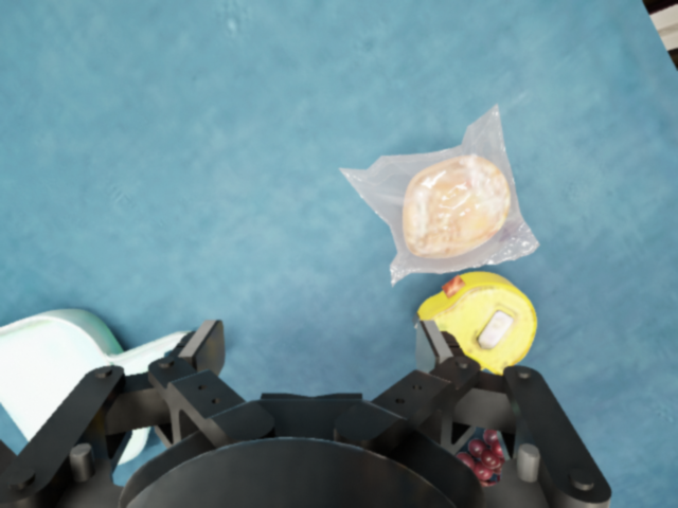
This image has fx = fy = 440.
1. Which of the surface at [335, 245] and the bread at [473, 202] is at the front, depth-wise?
For the surface at [335, 245] versus the bread at [473, 202], closer to the camera is the bread at [473, 202].
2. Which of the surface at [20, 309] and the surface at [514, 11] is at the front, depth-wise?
For the surface at [20, 309] versus the surface at [514, 11], closer to the camera is the surface at [514, 11].
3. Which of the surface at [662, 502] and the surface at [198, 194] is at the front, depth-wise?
For the surface at [662, 502] versus the surface at [198, 194], closer to the camera is the surface at [198, 194].
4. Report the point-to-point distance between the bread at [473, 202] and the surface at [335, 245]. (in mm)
The actual distance between the bread at [473, 202] and the surface at [335, 245] is close to 108 millimetres.
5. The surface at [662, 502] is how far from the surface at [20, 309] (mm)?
The surface at [20, 309] and the surface at [662, 502] sit about 582 millimetres from each other.
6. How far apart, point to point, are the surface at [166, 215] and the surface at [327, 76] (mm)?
A straight line from the surface at [166, 215] to the surface at [327, 76] would be 158 millimetres long.
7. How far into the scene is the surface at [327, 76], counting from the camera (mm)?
The camera is separated from the surface at [327, 76] by 312 millimetres.
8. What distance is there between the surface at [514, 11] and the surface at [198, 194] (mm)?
Straight-line distance, the surface at [514, 11] to the surface at [198, 194]: 257 millimetres.
